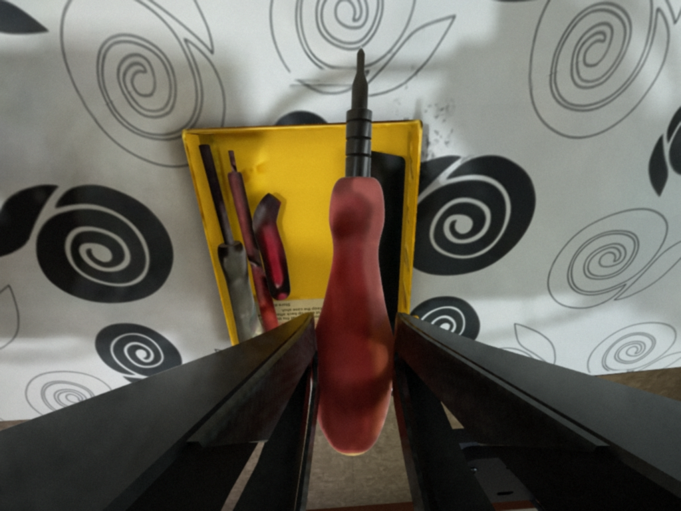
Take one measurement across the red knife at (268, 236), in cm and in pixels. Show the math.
True span ≈ 5.8 cm
Edges: (264, 195), (276, 299)
Span in the image = √((276 - 264)² + (299 - 195)²) = 105 px
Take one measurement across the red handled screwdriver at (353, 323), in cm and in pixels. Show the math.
True span ≈ 9.5 cm
Edges: (349, 109), (357, 454)
Span in the image = √((357 - 349)² + (454 - 109)²) = 345 px
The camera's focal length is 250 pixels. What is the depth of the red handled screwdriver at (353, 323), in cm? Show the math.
Distance = focal length · true span / span in the image = 250 · 9.5 / 345 = 6.9 cm
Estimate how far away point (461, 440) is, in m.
0.217
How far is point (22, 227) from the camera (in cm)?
13.2
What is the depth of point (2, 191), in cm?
12.5
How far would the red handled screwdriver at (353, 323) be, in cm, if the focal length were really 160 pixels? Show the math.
Distance = focal length · true span / span in the image = 160 · 9.5 / 345 = 4.4 cm
